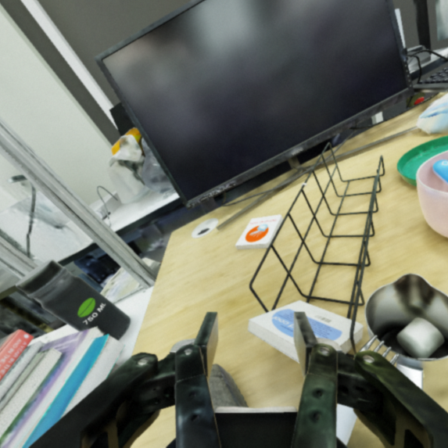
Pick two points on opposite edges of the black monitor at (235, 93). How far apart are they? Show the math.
True span ≈ 72.8 cm
Opposite edges: (147, 145), (392, 1)
Span in pixels = √((392 − 147)² + (145 − 1)²) = 284 px
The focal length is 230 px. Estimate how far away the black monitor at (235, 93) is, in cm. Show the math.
Distance = focal length × true span ÷ span in pixels = 230 × 72.8 ÷ 284 = 59.0 cm
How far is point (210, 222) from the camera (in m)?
0.711
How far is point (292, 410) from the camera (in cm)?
8.0
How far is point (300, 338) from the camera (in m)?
0.128
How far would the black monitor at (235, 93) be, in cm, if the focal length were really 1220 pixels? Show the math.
Distance = focal length × true span ÷ span in pixels = 1220 × 72.8 ÷ 284 = 312.7 cm
